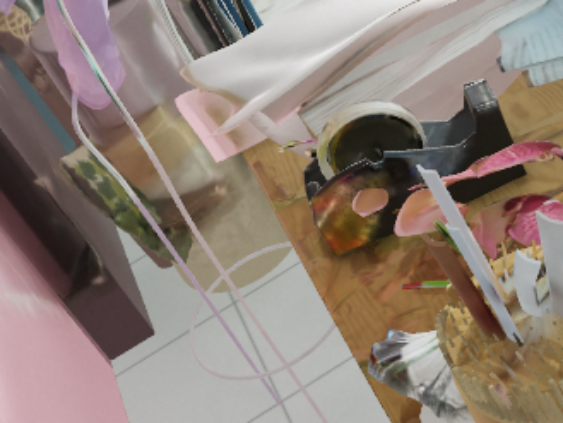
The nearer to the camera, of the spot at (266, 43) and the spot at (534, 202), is the spot at (534, 202).
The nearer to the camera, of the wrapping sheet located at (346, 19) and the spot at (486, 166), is the spot at (486, 166).
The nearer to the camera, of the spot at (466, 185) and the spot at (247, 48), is the spot at (466, 185).
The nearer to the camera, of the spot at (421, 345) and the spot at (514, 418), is the spot at (514, 418).
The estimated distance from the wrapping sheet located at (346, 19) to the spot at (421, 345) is 0.462 m.
